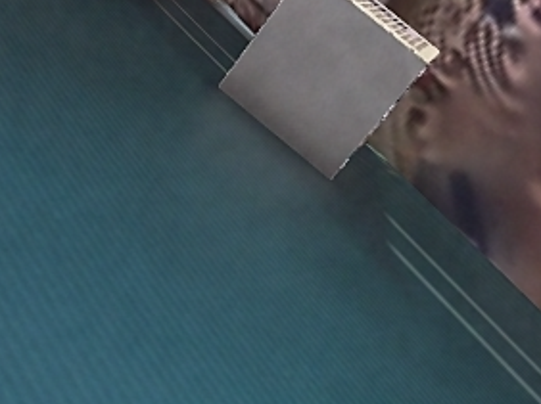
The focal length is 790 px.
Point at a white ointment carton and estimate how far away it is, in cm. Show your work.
Location: (315, 58)
Opposite edges: (268, 19), (386, 116)
Apparent size = sqrt((386 - 268)^2 + (116 - 19)^2) = 153 px
Physical size ≈ 4.4 cm
Distance = focal length * physical size / apparent size = 790 * 4.4 / 153 = 22.7 cm
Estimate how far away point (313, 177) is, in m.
0.223
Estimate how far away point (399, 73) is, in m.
0.219
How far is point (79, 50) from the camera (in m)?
0.190
